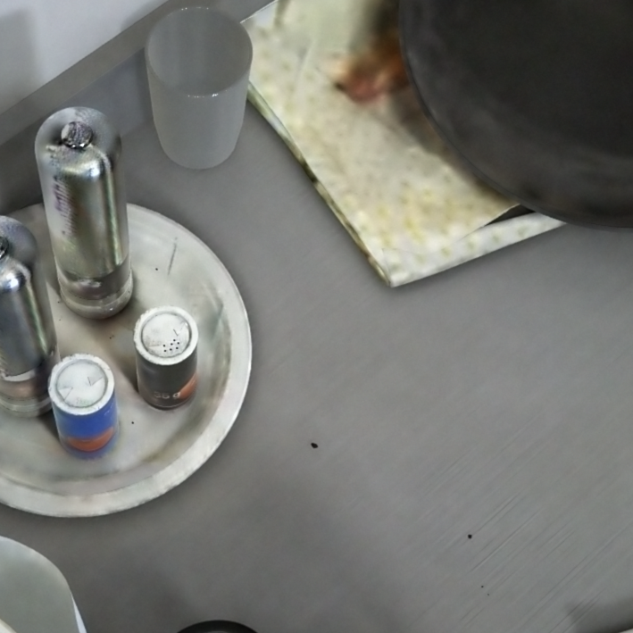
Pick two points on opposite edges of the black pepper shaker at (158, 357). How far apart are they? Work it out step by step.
True span: about 3.9 cm
Edge pixels: (135, 357), (197, 357)
Span in the image = 197 - 135 = 62 px
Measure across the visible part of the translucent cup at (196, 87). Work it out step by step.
True span: about 6.7 cm
Edge pixels: (149, 87), (248, 87)
Span in the image = 248 - 149 = 99 px
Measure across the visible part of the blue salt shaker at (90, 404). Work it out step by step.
True span: about 3.9 cm
Edge pixels: (53, 410), (116, 400)
Span in the image = sqrt((116 - 53)^2 + (410 - 400)^2) = 64 px
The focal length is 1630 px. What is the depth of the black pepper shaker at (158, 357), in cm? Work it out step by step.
Depth = focal length * true span / span in the image = 1630 * 3.9 / 62 = 102.5 cm
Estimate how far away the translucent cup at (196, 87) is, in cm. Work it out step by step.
Depth = focal length * true span / span in the image = 1630 * 6.7 / 99 = 110.3 cm
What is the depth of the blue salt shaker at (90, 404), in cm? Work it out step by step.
Depth = focal length * true span / span in the image = 1630 * 3.9 / 64 = 99.3 cm
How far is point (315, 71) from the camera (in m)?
1.20
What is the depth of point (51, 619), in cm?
93.8
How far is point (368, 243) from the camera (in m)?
1.16
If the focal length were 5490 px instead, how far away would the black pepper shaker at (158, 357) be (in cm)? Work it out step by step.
Depth = focal length * true span / span in the image = 5490 * 3.9 / 62 = 345.3 cm
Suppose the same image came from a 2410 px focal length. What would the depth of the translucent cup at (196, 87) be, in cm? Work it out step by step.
Depth = focal length * true span / span in the image = 2410 * 6.7 / 99 = 163.1 cm
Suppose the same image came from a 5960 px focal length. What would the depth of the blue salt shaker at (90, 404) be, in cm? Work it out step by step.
Depth = focal length * true span / span in the image = 5960 * 3.9 / 64 = 363.2 cm
